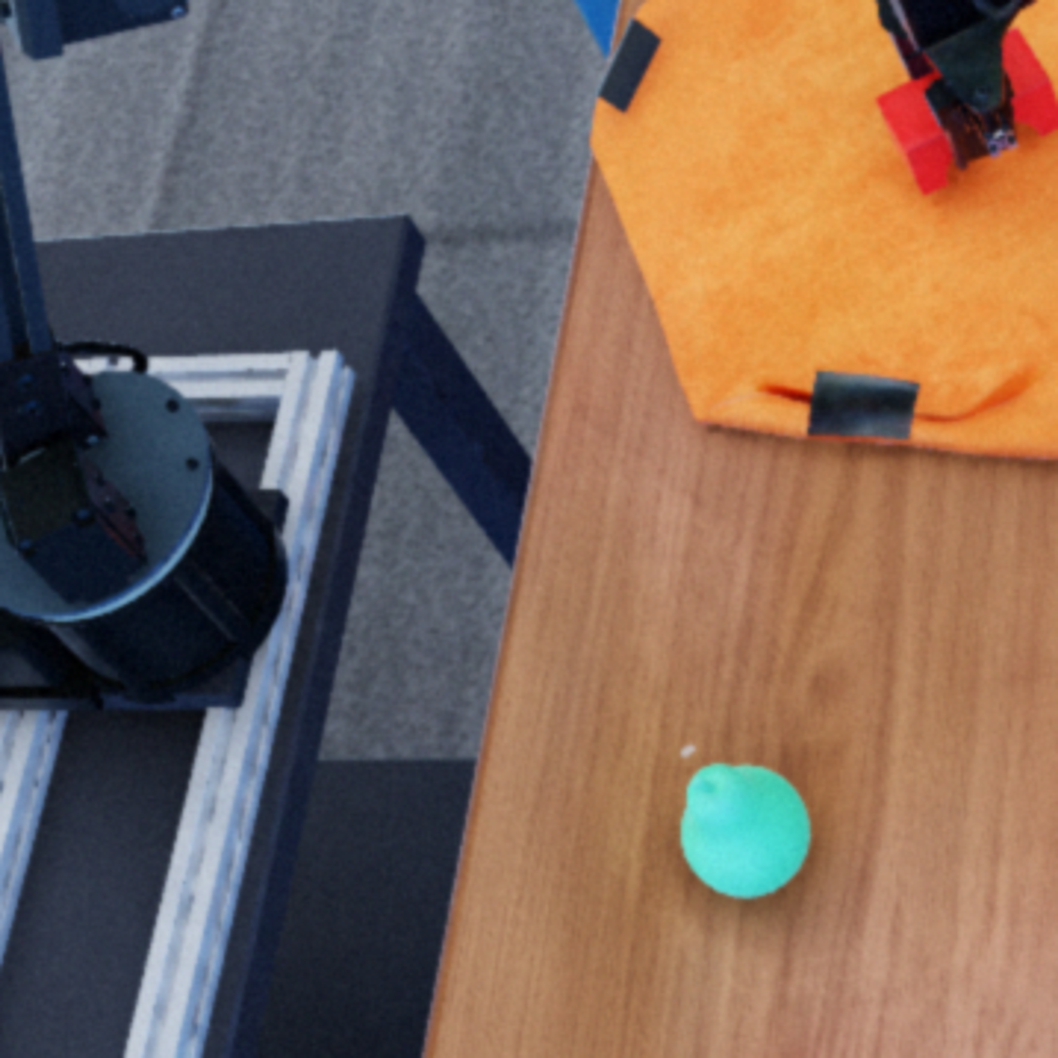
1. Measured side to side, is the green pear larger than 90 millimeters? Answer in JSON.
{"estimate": false}
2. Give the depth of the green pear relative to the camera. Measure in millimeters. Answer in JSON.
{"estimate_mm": 1026}
